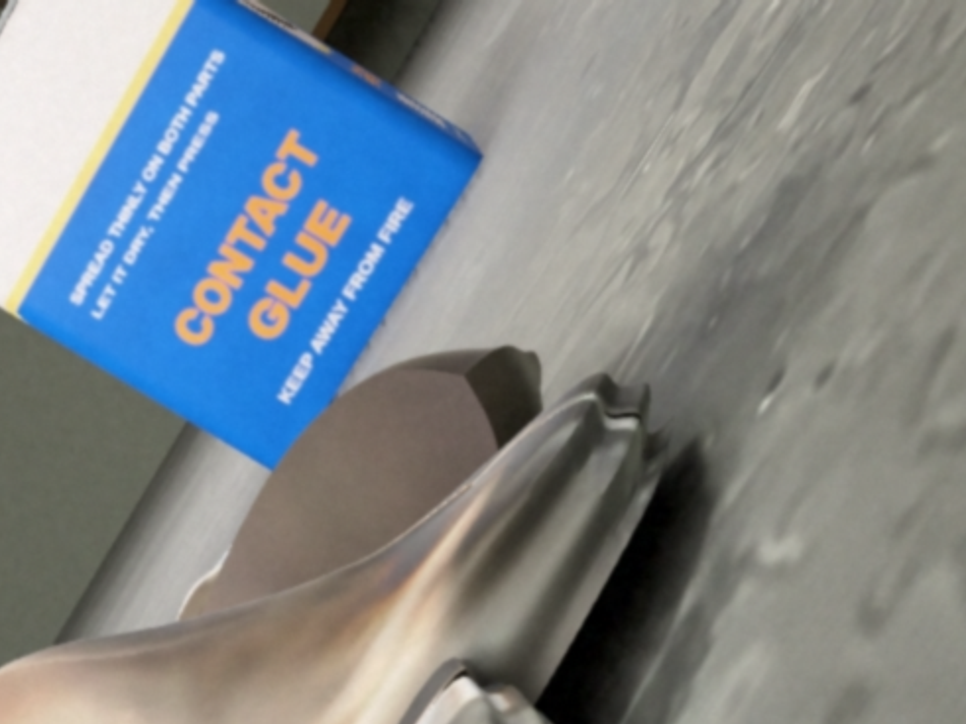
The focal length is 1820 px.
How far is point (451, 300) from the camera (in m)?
0.797
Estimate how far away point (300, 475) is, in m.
0.406
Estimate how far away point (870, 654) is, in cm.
22.3
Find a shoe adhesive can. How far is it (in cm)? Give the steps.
Pixel: (130, 154)
Edges: (81, 356), (283, 17)
Span in pixels = √((283 - 81)² + (356 - 17)²) = 395 px
Physical span ≈ 22.1 cm
Distance = focal length × physical span / span in pixels = 1820 × 22.1 / 395 = 101.8 cm
